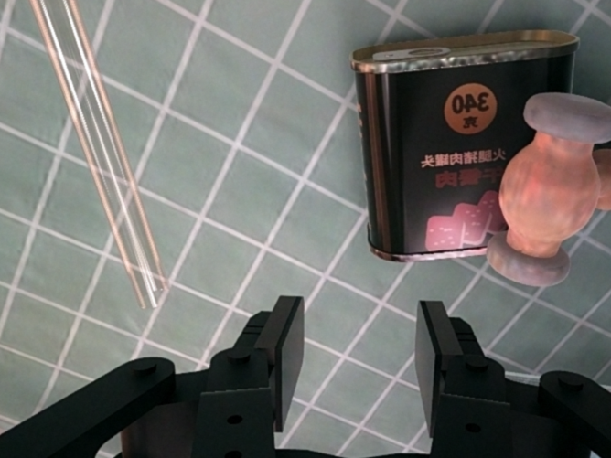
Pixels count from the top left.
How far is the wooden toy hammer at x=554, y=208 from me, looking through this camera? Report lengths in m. 0.190
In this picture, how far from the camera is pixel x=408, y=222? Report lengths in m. 0.238
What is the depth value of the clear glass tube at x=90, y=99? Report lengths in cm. 25.9
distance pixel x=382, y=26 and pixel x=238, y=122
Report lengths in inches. 3.4
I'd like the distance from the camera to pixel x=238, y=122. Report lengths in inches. 10.9
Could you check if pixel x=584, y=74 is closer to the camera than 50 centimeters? yes
